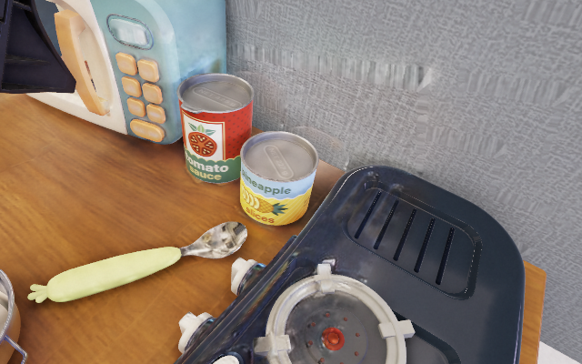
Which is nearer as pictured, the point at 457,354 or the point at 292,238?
the point at 457,354

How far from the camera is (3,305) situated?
242mm

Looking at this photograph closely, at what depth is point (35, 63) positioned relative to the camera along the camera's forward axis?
279 millimetres

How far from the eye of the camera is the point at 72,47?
12.00 inches

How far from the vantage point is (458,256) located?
268 mm

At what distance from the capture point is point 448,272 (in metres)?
0.256

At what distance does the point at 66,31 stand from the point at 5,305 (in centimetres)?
21.7

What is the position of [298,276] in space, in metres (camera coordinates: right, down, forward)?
(0.005, 0.063, 0.240)

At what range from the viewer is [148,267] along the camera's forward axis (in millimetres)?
264

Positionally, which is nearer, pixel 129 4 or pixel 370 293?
pixel 370 293

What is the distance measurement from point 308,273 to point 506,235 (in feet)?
0.546

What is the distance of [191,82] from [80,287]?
0.191 m

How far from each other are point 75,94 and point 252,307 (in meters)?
0.309

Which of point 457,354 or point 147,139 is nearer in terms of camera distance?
point 457,354

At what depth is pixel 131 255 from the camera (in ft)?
0.870

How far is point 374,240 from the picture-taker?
269 millimetres

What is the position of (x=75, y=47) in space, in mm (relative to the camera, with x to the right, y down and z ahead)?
(-185, -115, 305)
